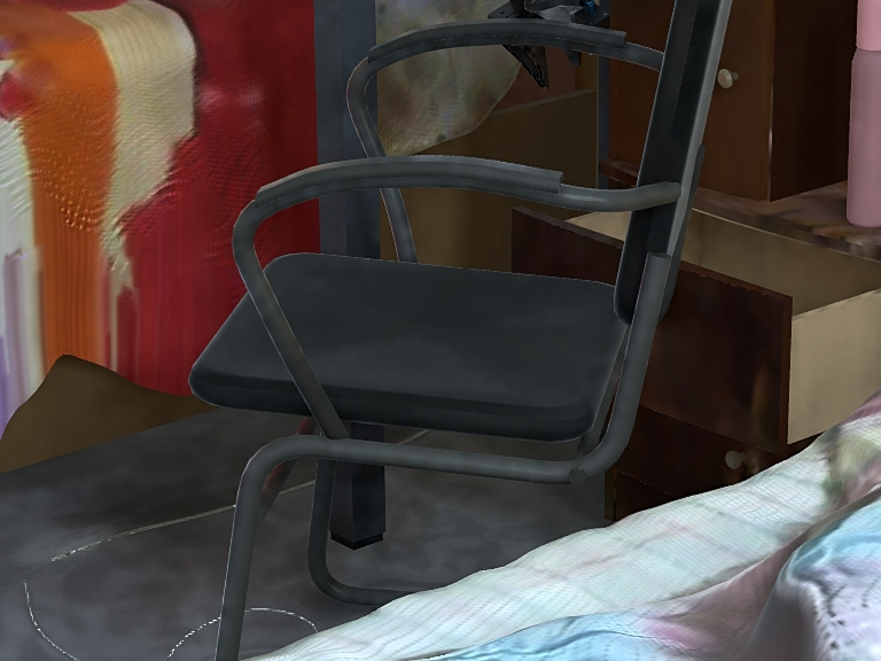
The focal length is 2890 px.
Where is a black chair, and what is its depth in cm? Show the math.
Position in the image: (390, 347)
Edge pixels: (234, 258), (643, 381)
Apparent span = sqrt((643 - 234)^2 + (381 - 258)^2) = 427 px
Physical span: about 40.3 cm
Depth = focal length * physical span / apparent span = 2890 * 40.3 / 427 = 272.8 cm
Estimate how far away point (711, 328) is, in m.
3.113
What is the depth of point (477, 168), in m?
2.618
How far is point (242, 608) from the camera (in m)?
2.854
